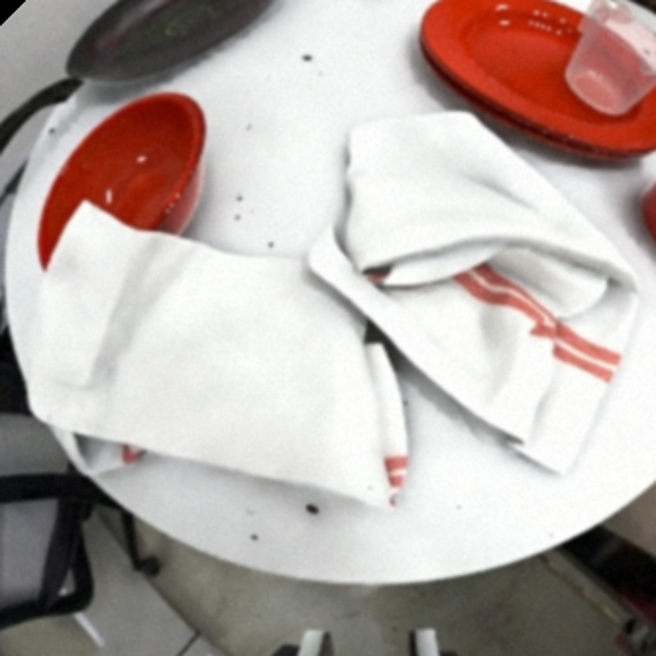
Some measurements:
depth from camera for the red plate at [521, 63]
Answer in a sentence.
The camera is 255 millimetres from the red plate at [521, 63].
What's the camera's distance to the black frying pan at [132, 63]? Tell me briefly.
294 millimetres, roughly.
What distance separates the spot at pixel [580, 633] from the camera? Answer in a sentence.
The camera is 668 millimetres from the spot at pixel [580, 633].
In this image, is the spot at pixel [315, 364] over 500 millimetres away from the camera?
no
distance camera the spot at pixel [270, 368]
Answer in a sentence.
It's about 220 millimetres away.
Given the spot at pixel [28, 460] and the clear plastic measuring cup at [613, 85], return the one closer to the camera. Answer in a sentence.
The clear plastic measuring cup at [613, 85] is in front.
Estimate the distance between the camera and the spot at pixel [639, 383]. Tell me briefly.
About 196 millimetres.
